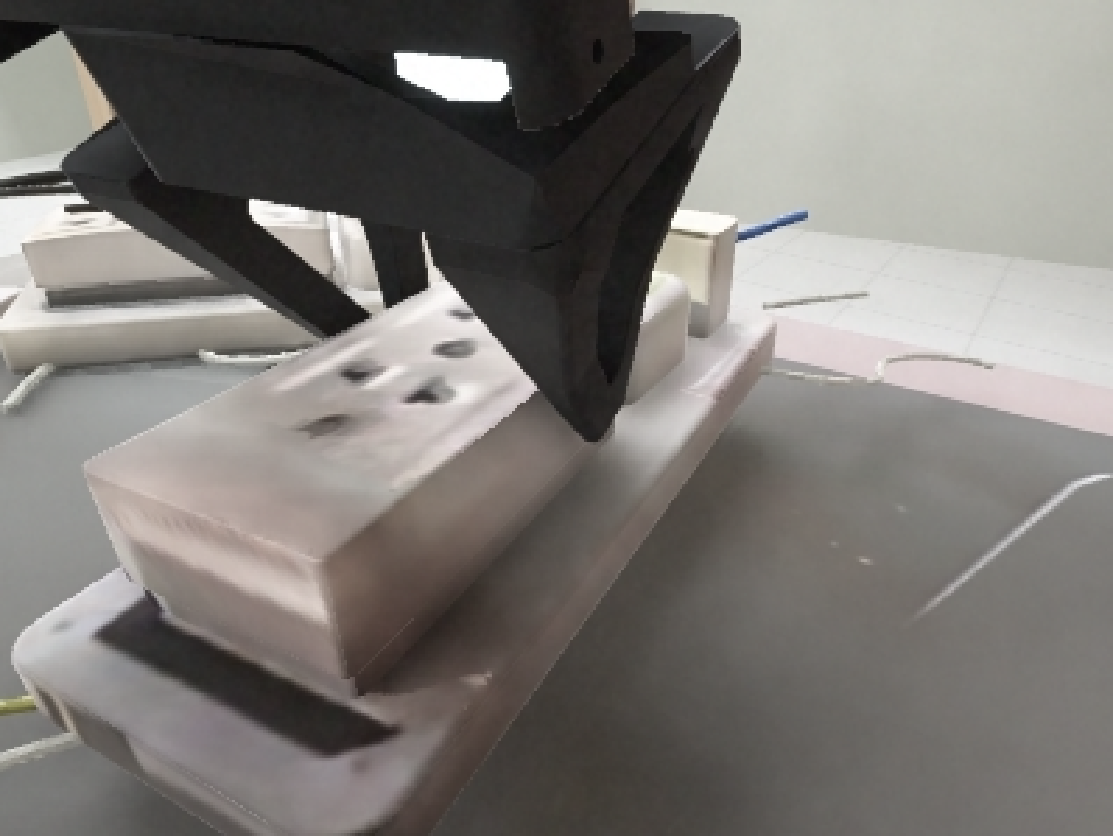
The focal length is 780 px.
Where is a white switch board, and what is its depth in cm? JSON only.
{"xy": [320, 563], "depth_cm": 10.2}
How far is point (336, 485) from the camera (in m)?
0.116
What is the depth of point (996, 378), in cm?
32.3
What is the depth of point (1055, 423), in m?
0.292
